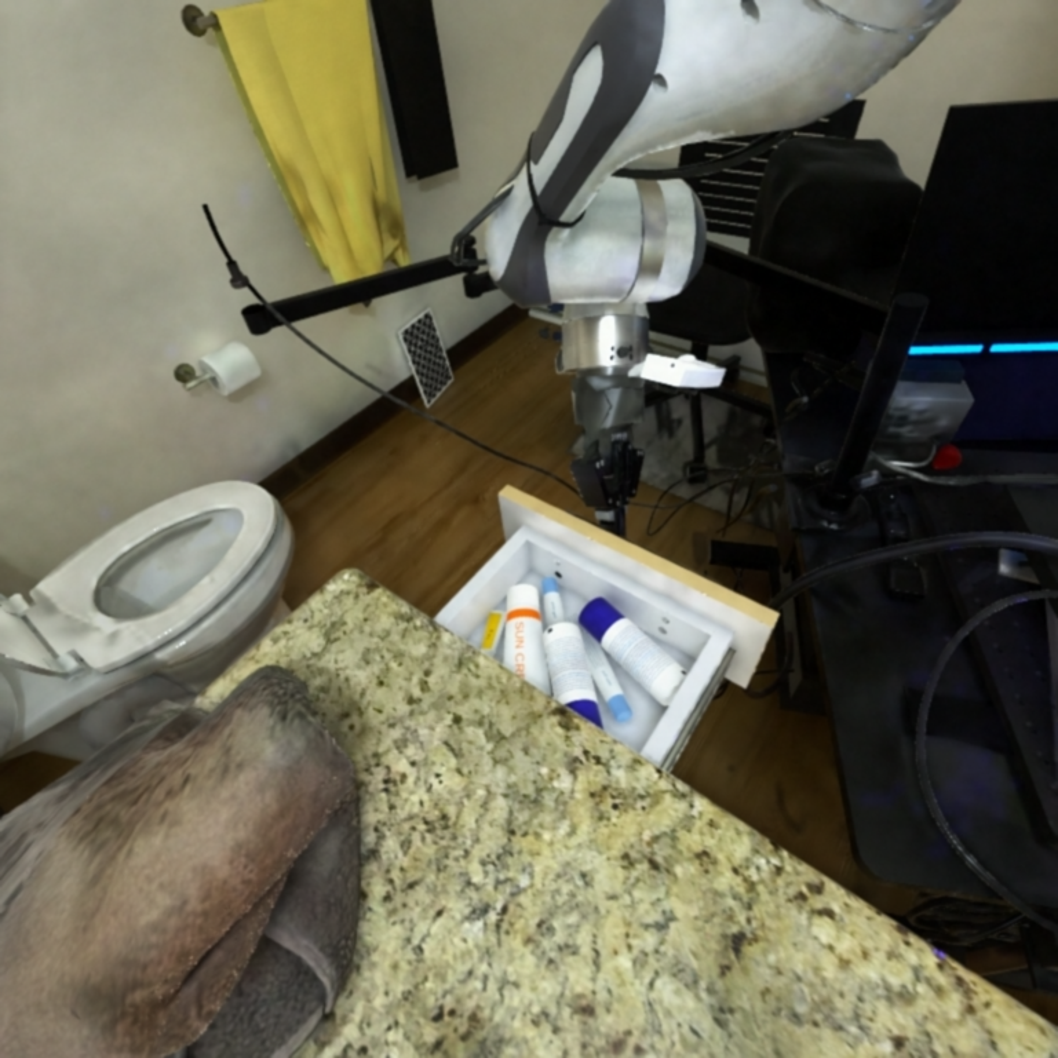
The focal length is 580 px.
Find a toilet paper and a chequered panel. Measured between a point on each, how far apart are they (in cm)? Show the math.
Toilet paper: at (239, 361), depth ~ 142.3 cm
Chequered panel: at (434, 380), depth ~ 210.1 cm
Offset across the image ~ 38.8 cm
Depth offset = 210.1 - 142.3 = 67.8 cm
Distance = sqrt(offset across the image**2 + depth offset**2) = sqrt(38.8**2 + 67.8**2) = 78.1 cm
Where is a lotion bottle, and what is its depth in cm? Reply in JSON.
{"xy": [624, 641], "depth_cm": 55.3}
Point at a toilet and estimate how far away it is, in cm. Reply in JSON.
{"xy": [124, 641], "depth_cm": 98.3}
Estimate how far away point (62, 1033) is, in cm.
23.3
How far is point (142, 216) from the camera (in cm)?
123.4
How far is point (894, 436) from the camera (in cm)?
67.3
